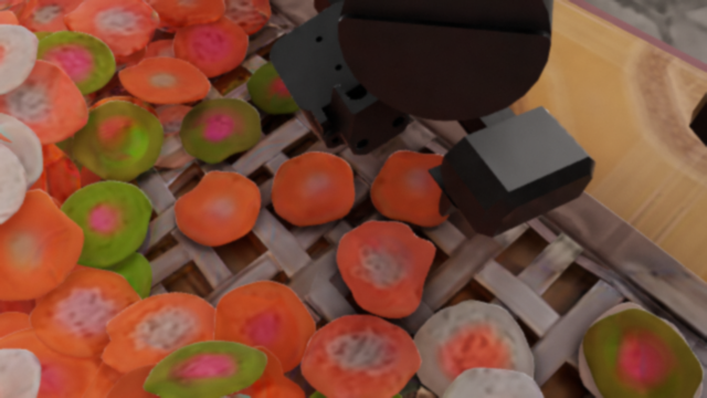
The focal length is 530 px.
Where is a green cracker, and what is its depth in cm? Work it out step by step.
Location: (628, 353)
Edges: (583, 352), (692, 352)
Apparent size = 692 - 583 = 109 px
Physical size ~ 5.9 cm
Depth = focal length * physical size / apparent size = 530 * 5.9 / 109 = 28.7 cm
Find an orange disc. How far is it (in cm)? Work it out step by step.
Location: (159, 75)
Edges: (120, 80), (208, 80)
Apparent size = 208 - 120 = 88 px
Physical size ~ 6.7 cm
Depth = focal length * physical size / apparent size = 530 * 6.7 / 88 = 40.4 cm
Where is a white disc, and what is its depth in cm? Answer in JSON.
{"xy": [503, 348], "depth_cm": 31.6}
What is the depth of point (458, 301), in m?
0.349
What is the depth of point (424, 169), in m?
0.382
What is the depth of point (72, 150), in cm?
38.4
